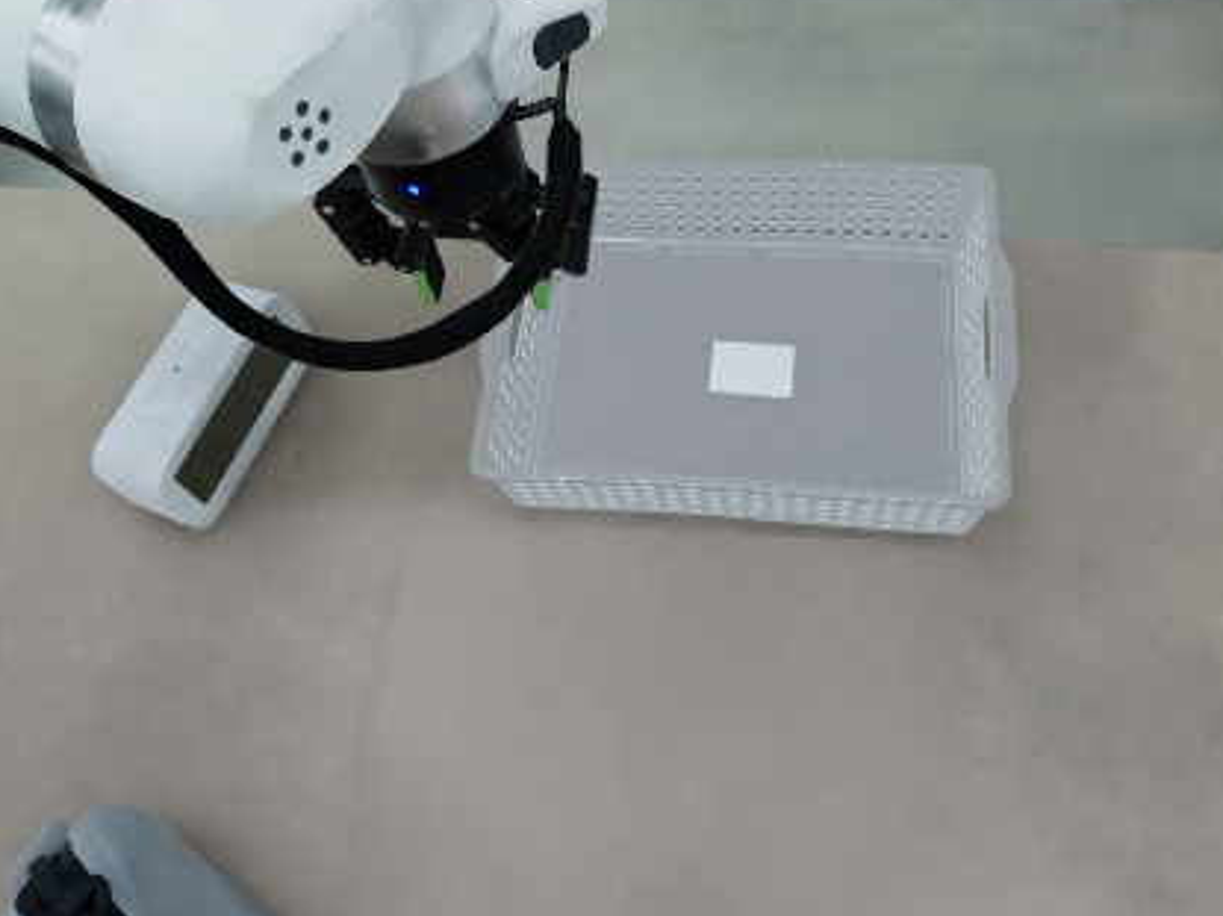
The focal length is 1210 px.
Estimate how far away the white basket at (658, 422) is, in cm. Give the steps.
True size ≈ 21.8 cm
Edge pixels: (737, 517), (761, 159)
Size in the image = √((761 - 737)² + (517 - 159)²) = 359 px
Distance = focal length · true size / size in the image = 1210 · 21.8 / 359 = 73.5 cm
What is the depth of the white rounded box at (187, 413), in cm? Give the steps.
True size ≈ 8.2 cm
Edge pixels: (137, 382), (255, 456)
Size in the image = √((255 - 137)² + (456 - 382)²) = 139 px
Distance = focal length · true size / size in the image = 1210 · 8.2 / 139 = 71.4 cm
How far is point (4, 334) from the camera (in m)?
0.792
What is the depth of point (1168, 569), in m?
0.676
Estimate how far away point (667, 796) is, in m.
0.629
